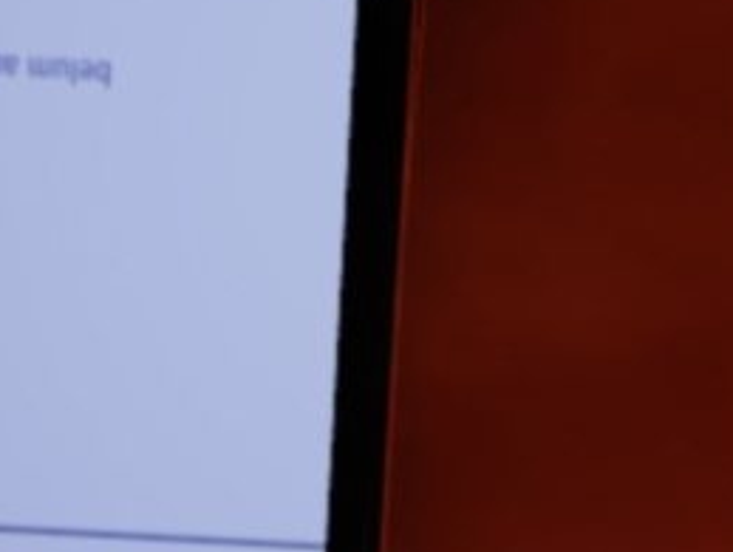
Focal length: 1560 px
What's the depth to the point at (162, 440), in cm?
Roughly 14.7 centimeters.
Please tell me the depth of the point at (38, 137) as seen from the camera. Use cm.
Roughly 14.2 centimeters.
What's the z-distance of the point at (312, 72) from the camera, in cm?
Roughly 14.0 centimeters.
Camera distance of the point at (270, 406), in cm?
Roughly 14.5 centimeters.
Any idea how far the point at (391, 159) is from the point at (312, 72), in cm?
Roughly 1.1 centimeters.
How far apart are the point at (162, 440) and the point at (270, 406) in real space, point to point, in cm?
Roughly 1.0 centimeters.
